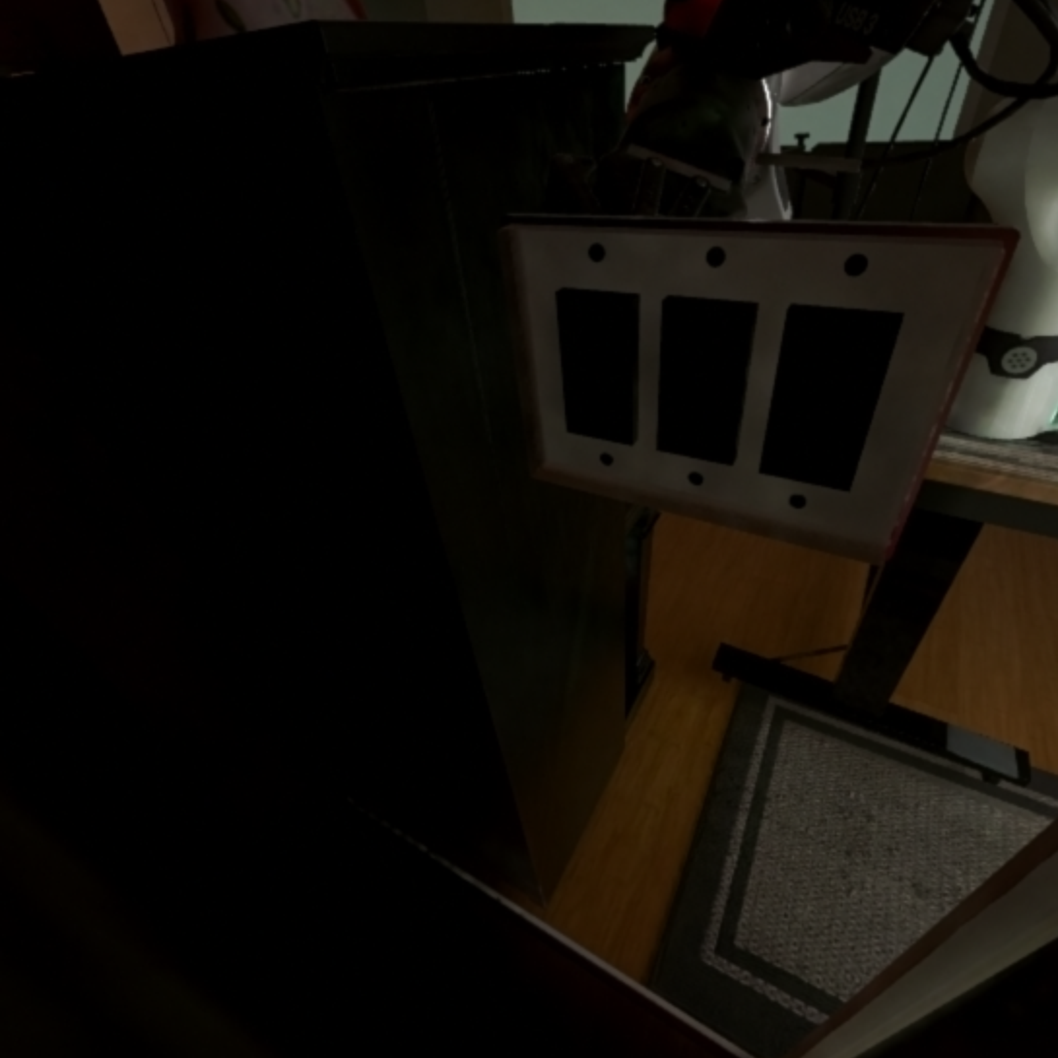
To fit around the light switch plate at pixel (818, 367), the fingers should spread 4.9 inches.
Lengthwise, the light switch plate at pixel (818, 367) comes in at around 7.0 inches.
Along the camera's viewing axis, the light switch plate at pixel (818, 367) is 7.7 inches out.
